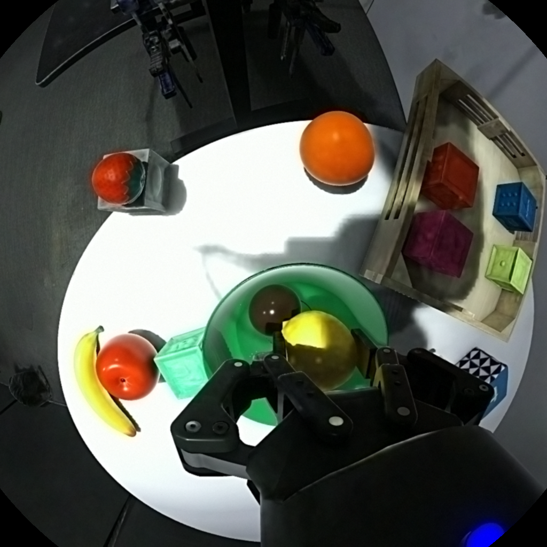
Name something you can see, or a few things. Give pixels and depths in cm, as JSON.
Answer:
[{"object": "pink block", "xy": [432, 241], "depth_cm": 20.3}, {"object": "orange ball", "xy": [326, 142], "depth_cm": 16.9}, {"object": "small red fruit", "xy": [122, 181], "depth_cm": 14.4}, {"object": "banana", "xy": [88, 373], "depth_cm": 23.1}]

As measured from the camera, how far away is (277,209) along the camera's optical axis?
0.239 metres

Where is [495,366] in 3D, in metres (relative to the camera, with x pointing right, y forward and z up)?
(0.324, 0.223, -0.135)

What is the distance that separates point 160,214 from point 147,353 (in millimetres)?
149

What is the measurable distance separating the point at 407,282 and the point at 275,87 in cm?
109.0

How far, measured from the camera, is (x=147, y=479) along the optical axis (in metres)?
0.311

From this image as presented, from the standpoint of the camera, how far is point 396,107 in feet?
2.922

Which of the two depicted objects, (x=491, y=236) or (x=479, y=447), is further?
(x=491, y=236)

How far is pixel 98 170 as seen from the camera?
137mm

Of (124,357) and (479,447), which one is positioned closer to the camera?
(479,447)

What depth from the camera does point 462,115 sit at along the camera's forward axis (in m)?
0.219

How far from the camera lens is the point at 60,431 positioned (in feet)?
2.687

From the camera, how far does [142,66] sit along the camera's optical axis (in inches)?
31.42

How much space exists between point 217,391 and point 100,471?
4.377 ft

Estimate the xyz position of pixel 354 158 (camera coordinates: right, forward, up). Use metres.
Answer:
(0.066, 0.172, 0.094)

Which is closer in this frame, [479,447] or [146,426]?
[479,447]

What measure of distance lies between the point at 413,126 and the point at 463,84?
11.3 centimetres

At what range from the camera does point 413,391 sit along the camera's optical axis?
0.363 feet
